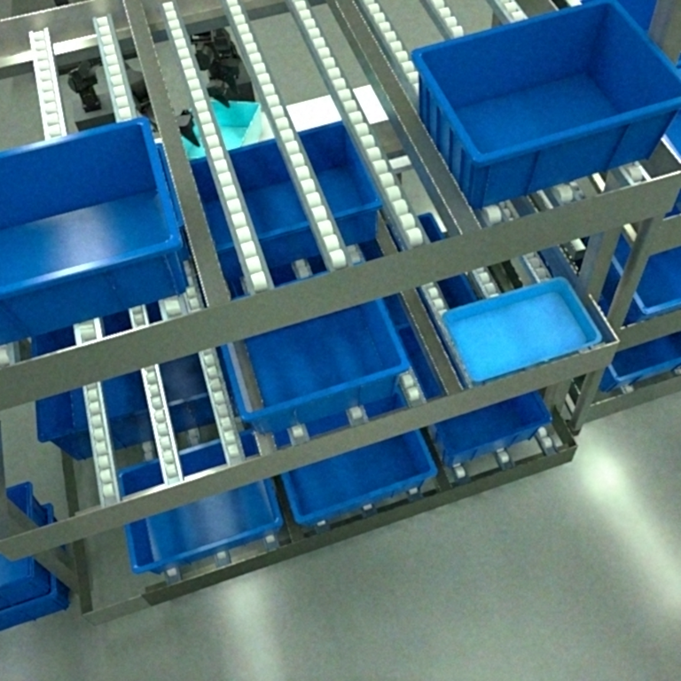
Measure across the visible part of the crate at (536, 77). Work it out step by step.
Physical size ≈ 30.4 cm
Edges: (526, 18), (575, 179)
Size in the image = √((575 - 526)² + (179 - 18)²) = 168 px
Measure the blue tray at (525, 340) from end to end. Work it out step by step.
Physical size ≈ 32.8 cm
Edges: (455, 348), (584, 307)
Size in the image = √((584 - 455)² + (348 - 307)²) = 135 px
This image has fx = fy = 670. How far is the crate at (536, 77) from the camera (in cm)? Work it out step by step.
Distance from the camera = focal length × physical size / size in the image = 670 × 30.4 / 168 = 121.2 cm
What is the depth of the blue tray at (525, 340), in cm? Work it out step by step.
Distance from the camera = focal length × physical size / size in the image = 670 × 32.8 / 135 = 162.8 cm
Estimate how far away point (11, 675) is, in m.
1.874
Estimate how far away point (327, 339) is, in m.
1.629
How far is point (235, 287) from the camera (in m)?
2.216
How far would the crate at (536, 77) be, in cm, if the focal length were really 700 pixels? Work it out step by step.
Distance from the camera = focal length × physical size / size in the image = 700 × 30.4 / 168 = 126.7 cm
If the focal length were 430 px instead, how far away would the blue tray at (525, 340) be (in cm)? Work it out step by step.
Distance from the camera = focal length × physical size / size in the image = 430 × 32.8 / 135 = 104.5 cm
